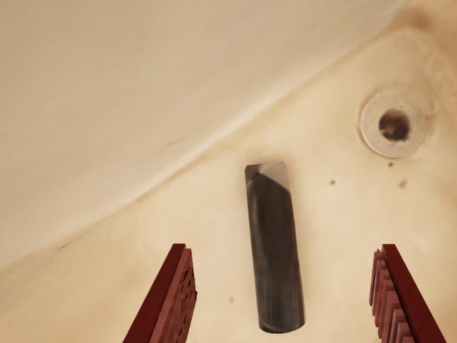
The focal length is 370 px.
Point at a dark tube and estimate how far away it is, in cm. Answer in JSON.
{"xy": [282, 262], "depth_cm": 25.4}
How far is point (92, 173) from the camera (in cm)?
14.1
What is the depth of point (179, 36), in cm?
8.8
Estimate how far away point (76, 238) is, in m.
0.235
